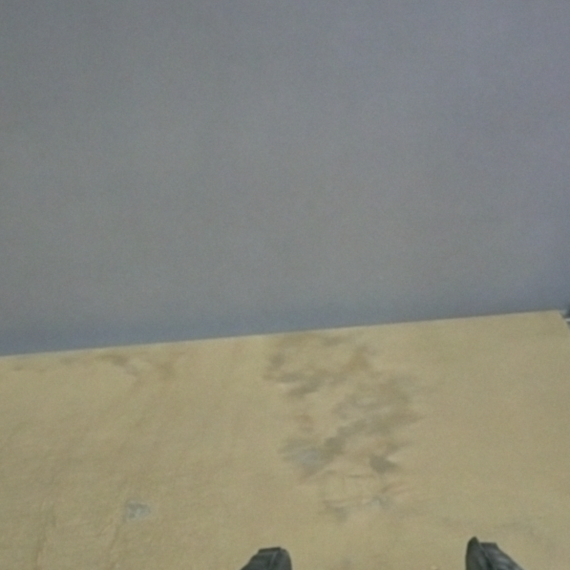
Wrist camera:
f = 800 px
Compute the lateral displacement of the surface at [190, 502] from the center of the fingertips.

10.8 cm to the left.

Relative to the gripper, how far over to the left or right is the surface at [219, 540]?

Roughly 8.7 cm to the left.

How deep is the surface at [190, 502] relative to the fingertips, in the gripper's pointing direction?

About 22.2 cm along the axis.

